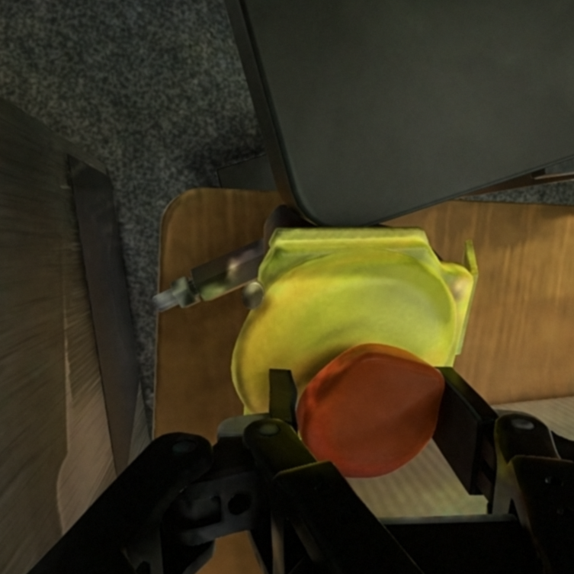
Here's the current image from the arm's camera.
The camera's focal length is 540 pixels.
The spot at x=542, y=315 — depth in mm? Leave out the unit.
302
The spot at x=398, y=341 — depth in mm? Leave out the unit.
168
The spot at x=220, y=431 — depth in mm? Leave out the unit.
129
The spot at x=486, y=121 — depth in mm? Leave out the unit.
182
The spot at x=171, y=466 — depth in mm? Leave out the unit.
106
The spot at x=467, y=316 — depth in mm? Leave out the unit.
189
